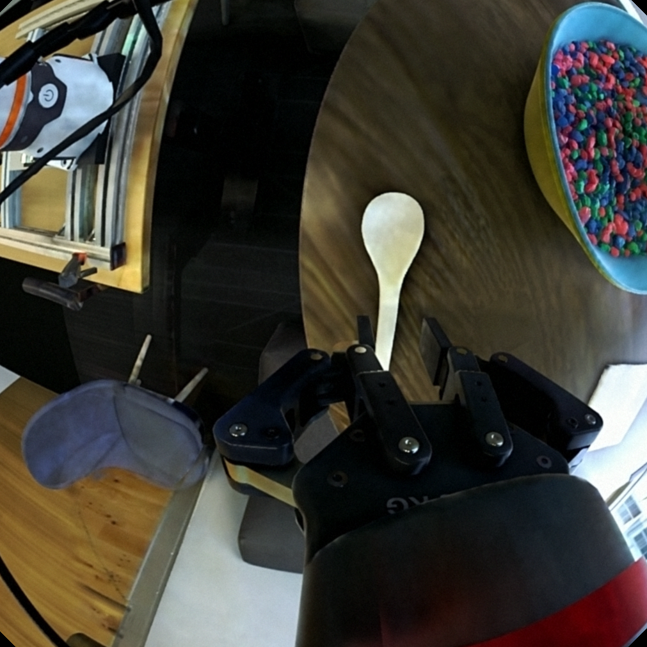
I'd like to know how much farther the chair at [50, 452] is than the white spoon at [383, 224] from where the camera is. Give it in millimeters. 791 mm
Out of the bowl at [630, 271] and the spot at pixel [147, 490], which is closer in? the bowl at [630, 271]
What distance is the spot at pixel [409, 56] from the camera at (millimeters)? 132 mm
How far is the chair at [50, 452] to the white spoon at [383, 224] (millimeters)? 1699 mm
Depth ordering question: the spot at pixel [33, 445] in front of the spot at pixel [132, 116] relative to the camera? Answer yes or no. no
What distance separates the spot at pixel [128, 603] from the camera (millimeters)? 736 mm
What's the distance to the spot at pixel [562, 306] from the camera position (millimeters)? 192 mm
